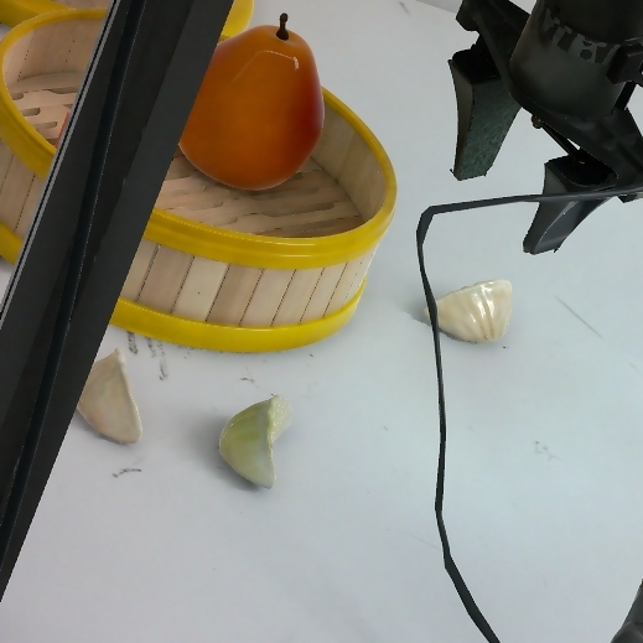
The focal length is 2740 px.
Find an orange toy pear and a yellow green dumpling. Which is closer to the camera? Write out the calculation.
Orange toy pear: pixel (270, 84), depth ≈ 140.4 cm
Yellow green dumpling: pixel (250, 450), depth ≈ 127.0 cm
Compare the depths: 127.0 < 140.4
Closer to the camera: yellow green dumpling
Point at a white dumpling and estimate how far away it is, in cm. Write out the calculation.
Pixel: (463, 312)
Edges: (472, 285), (480, 342)
Span in the image = sqrt((480 - 472)^2 + (342 - 285)^2) = 58 px
Physical span ≈ 3.2 cm
Depth = focal length * physical span / span in the image = 2740 * 3.2 / 58 = 151.2 cm
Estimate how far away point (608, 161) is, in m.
1.337
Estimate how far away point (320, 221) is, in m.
1.452
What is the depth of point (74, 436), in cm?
125.4
